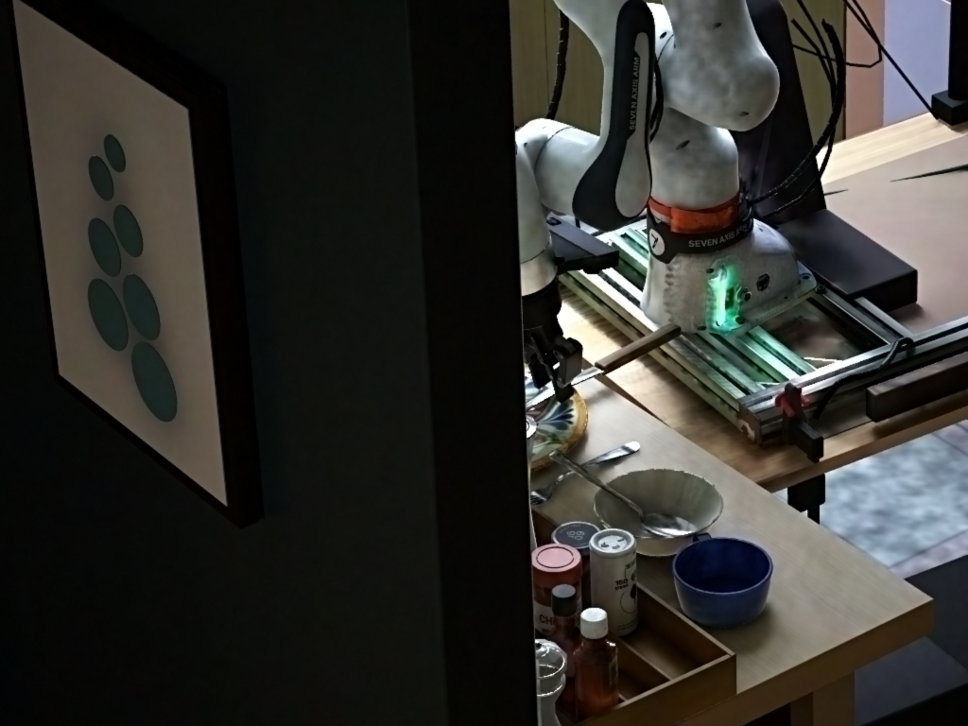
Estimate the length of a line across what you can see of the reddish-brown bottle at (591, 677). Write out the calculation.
Real size ~ 4.5 cm
Opposite edges: (574, 678), (618, 676)
Size in pixels = sqrt((618 - 574)**2 + (678 - 676)**2) = 44 px
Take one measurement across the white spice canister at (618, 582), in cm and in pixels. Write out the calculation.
Real size ~ 4.9 cm
Opposite edges: (591, 584), (637, 582)
Size in pixels = sqrt((637 - 591)**2 + (584 - 582)**2) = 46 px
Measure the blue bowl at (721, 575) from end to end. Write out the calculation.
Real size ~ 10.5 cm
Opposite edges: (672, 571), (768, 591)
Size in pixels = sqrt((768 - 672)**2 + (591 - 571)**2) = 98 px
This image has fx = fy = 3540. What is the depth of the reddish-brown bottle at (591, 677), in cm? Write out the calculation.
Depth = focal length * real size / size in pixels = 3540 * 4.5 / 44 = 362.0 cm
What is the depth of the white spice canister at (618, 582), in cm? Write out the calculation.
Depth = focal length * real size / size in pixels = 3540 * 4.9 / 46 = 377.1 cm
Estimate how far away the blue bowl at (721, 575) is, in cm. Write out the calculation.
Depth = focal length * real size / size in pixels = 3540 * 10.5 / 98 = 379.3 cm
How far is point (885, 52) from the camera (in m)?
4.826
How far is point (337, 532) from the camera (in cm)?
346.9
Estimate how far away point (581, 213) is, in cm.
398.2
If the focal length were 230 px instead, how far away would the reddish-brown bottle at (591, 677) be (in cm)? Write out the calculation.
Depth = focal length * real size / size in pixels = 230 * 4.5 / 44 = 23.5 cm
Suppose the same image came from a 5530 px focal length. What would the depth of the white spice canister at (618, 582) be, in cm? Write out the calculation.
Depth = focal length * real size / size in pixels = 5530 * 4.9 / 46 = 589.1 cm
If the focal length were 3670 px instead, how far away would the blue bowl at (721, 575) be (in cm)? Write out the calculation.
Depth = focal length * real size / size in pixels = 3670 * 10.5 / 98 = 393.2 cm
